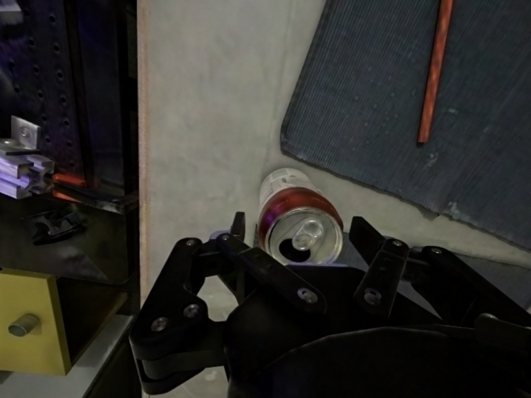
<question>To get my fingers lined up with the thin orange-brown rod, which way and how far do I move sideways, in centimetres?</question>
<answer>Right 14.1 centimeters.</answer>
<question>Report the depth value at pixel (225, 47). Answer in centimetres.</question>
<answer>20.1 centimeters.</answer>
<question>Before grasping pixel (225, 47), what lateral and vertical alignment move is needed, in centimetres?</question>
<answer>Left 6.8 centimeters, up 15.1 centimeters.</answer>
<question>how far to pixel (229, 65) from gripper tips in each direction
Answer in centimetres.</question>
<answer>Left 6.4 centimeters, up 13.4 centimeters, forward 8.5 centimeters.</answer>
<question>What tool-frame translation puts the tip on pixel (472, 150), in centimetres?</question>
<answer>Right 21.8 centimeters, up 4.8 centimeters, forward 8.2 centimeters.</answer>
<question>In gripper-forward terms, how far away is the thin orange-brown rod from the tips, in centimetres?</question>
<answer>7.5 centimeters.</answer>
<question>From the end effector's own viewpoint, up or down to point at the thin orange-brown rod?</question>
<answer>Up.</answer>
